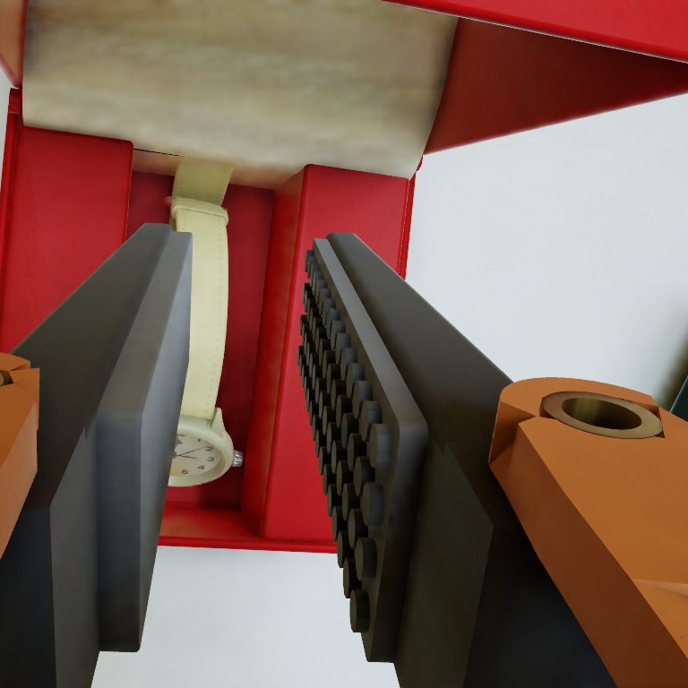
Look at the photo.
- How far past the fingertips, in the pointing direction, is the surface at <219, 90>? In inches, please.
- about 3.1 in
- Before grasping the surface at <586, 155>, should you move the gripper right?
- yes
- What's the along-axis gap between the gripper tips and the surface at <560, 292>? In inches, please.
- about 5.3 in
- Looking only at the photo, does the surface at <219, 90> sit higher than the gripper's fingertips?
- yes
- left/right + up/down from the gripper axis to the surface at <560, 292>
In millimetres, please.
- right by 105 mm, then down by 36 mm
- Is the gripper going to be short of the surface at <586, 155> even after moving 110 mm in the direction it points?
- yes
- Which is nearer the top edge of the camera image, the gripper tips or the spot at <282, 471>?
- the gripper tips
